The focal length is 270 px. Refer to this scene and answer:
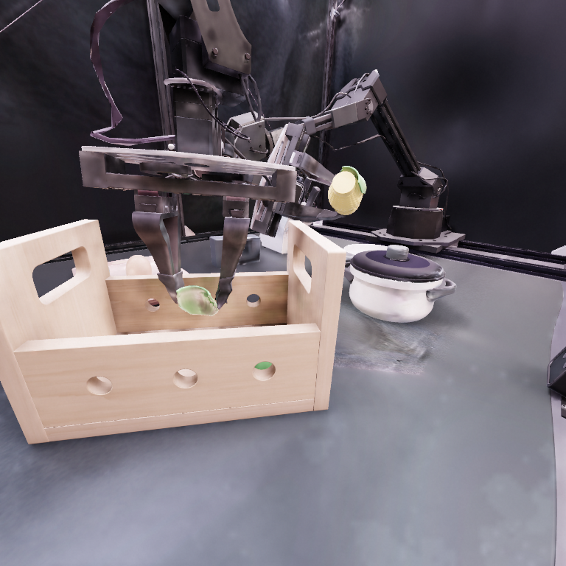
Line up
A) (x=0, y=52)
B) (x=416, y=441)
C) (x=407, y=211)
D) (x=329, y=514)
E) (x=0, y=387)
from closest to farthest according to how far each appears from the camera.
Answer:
(x=329, y=514), (x=416, y=441), (x=0, y=387), (x=0, y=52), (x=407, y=211)

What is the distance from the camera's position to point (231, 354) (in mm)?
174

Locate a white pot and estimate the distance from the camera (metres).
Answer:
(367, 296), 0.341 metres

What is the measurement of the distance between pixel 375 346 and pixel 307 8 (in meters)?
1.045

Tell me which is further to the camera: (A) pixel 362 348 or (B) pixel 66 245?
(A) pixel 362 348

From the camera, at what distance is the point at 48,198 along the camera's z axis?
20.30 inches

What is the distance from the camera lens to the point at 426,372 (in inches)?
9.91

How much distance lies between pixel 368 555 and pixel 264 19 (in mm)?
1042

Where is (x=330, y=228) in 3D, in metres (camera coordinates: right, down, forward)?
(0.183, -0.212, 1.024)

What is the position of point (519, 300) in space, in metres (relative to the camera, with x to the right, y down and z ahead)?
(0.374, 0.027, 0.419)

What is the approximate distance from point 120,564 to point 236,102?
0.287m

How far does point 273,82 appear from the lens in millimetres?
795

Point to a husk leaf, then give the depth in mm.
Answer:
[201,304], 236 mm

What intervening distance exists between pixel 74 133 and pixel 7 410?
539 millimetres

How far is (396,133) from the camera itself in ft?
1.870

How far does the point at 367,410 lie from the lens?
0.681 ft

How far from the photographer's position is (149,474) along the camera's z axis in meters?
0.158

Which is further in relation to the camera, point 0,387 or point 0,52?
point 0,52

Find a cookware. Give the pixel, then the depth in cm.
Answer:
[399,263], 33.5 cm

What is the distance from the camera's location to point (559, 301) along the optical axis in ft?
1.372
